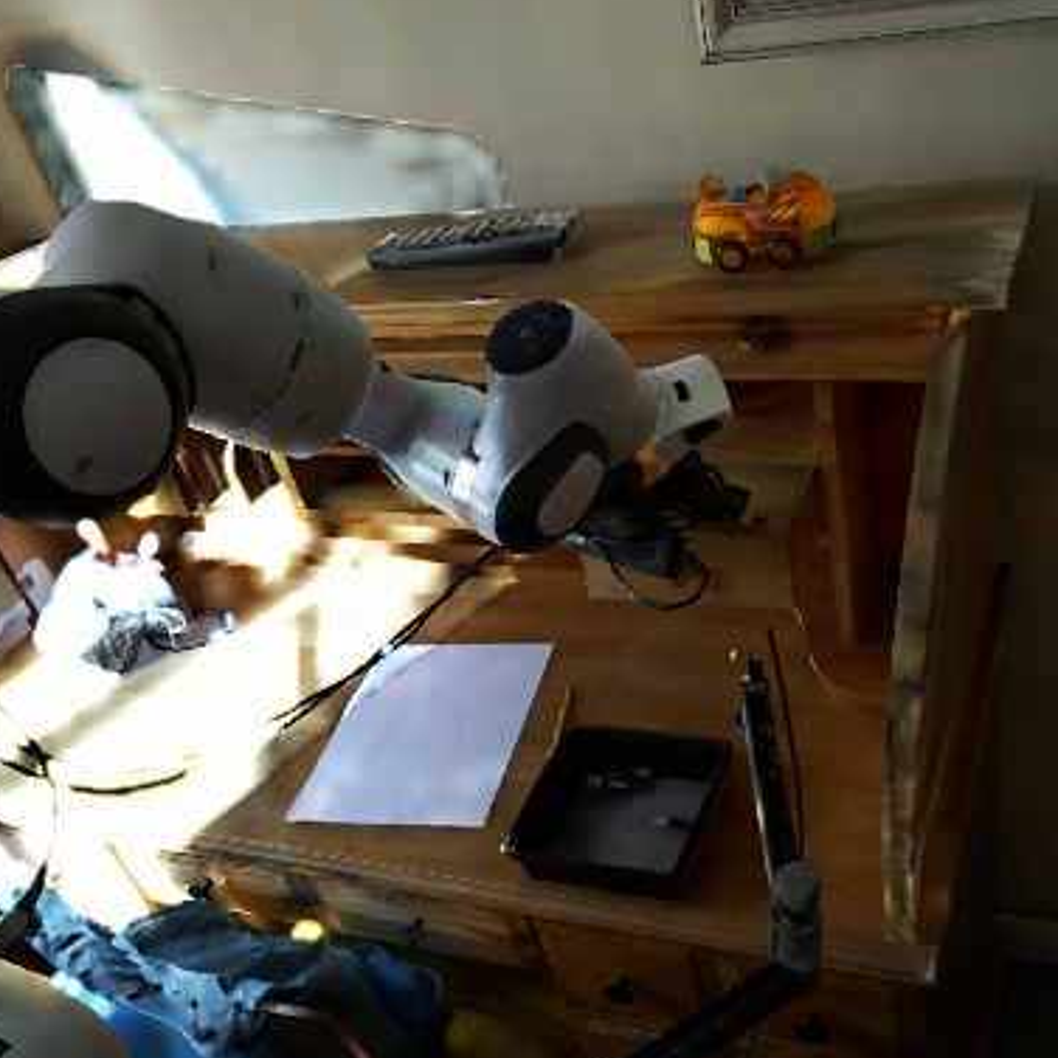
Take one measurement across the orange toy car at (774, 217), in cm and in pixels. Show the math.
Physical span: about 11.9 cm
Edge pixels: (695, 223), (838, 214)
Span in the image = sqrt((838 - 695)^2 + (223 - 214)^2) = 143 px
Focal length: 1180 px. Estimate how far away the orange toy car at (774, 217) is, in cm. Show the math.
Distance = focal length * physical span / span in the image = 1180 * 11.9 / 143 = 98.2 cm
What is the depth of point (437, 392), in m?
0.899
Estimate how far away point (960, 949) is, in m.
1.279
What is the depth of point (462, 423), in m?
0.876
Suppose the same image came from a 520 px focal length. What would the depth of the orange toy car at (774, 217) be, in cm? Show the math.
Distance = focal length * physical span / span in the image = 520 * 11.9 / 143 = 43.3 cm
